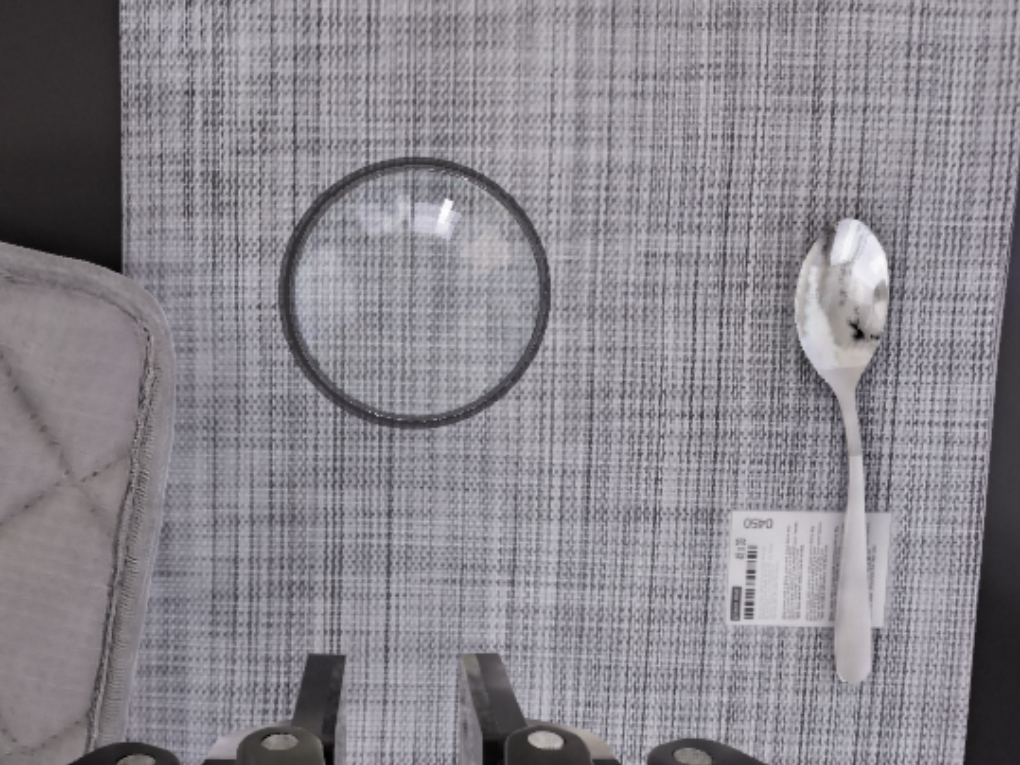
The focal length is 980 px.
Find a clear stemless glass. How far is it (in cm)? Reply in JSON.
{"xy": [432, 250], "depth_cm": 35.9}
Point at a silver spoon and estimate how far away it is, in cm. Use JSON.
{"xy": [837, 296], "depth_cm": 36.0}
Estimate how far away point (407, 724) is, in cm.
38.3
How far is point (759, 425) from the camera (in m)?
0.369
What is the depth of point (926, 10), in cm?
35.2
